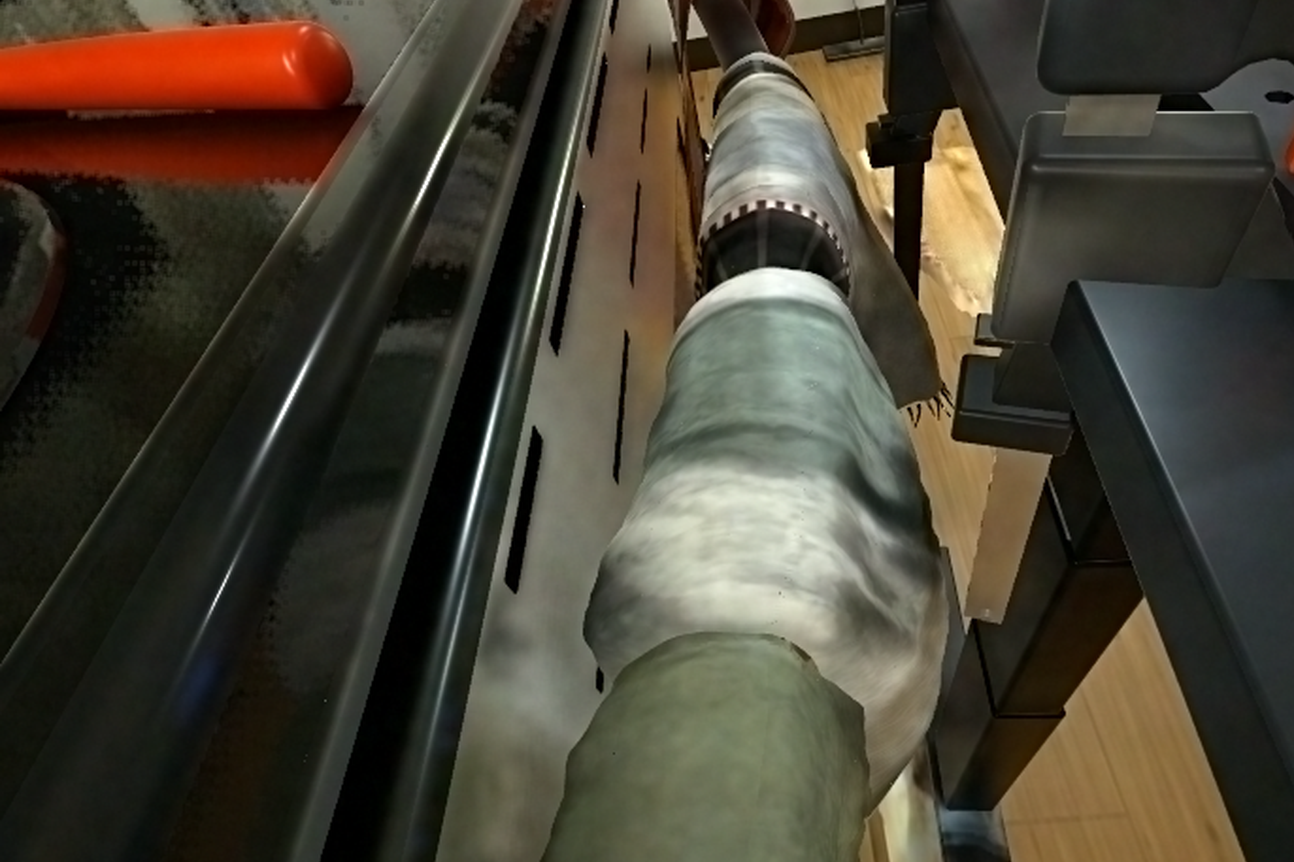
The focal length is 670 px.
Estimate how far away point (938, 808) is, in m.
0.762
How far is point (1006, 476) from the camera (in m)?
0.211
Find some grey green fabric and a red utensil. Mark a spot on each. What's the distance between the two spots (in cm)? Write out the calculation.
Grey green fabric: pixel (857, 574), depth ≈ 13.7 cm
Red utensil: pixel (310, 66), depth ≈ 14.6 cm
Difference in the image plane ≈ 15.9 cm
Depth difference = 14.6 − 13.7 = 0.9 cm
Straight-line distance = √(difference in the image plane² + depth difference²) = √(15.9² + 0.9²) = 15.9 cm
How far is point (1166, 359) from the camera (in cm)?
12.7
